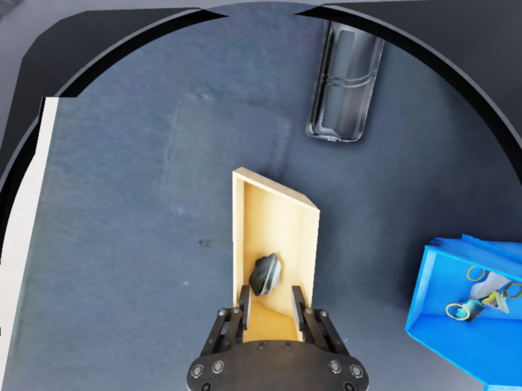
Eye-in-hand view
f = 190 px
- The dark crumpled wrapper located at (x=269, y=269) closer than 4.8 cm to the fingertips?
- Yes
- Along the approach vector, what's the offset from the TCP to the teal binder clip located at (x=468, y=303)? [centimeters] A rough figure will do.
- 5 cm
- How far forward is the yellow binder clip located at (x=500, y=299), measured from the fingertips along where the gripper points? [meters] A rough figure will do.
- 0.05 m
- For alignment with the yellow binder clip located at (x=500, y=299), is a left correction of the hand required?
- No
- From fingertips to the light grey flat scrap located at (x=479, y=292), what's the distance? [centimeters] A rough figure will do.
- 25 cm
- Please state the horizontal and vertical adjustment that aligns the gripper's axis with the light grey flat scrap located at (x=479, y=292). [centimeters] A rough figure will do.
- Right: 24 cm and down: 3 cm
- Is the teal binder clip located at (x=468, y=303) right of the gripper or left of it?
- Right
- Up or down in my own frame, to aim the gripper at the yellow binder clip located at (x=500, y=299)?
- Down
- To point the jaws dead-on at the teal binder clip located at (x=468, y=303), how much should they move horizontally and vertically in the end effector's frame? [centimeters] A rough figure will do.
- Right: 23 cm and down: 5 cm
